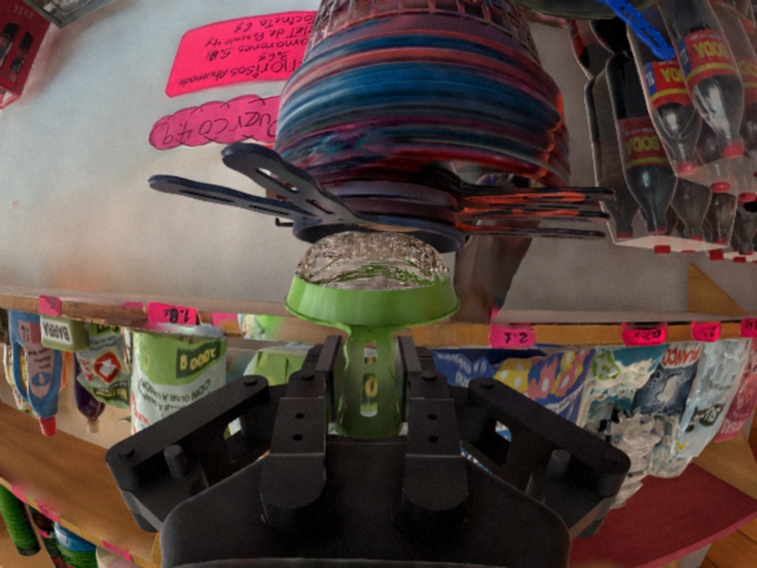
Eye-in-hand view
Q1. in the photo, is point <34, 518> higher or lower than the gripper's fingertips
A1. Lower.

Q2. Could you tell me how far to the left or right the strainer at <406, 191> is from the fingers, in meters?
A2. 0.025 meters to the right.

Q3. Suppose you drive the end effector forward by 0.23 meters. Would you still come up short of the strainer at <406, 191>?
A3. No.

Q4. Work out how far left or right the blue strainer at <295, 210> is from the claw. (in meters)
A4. 0.050 meters to the left.

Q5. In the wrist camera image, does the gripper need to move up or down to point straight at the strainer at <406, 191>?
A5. Up.

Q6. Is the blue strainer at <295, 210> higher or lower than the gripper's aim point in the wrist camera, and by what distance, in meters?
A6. 0.062 meters up.

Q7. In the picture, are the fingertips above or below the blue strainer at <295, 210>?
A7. Below.

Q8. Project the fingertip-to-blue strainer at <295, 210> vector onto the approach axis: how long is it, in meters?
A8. About 0.093 meters.

